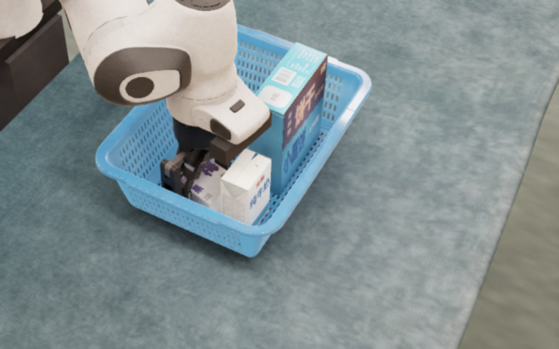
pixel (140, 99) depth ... 1.078 metres.
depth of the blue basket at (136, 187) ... 1.203 metres.
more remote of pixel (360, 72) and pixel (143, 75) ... Pixel (360, 72).
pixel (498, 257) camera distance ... 2.195 metres.
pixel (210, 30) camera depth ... 1.060 metres.
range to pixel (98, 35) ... 1.064 metres.
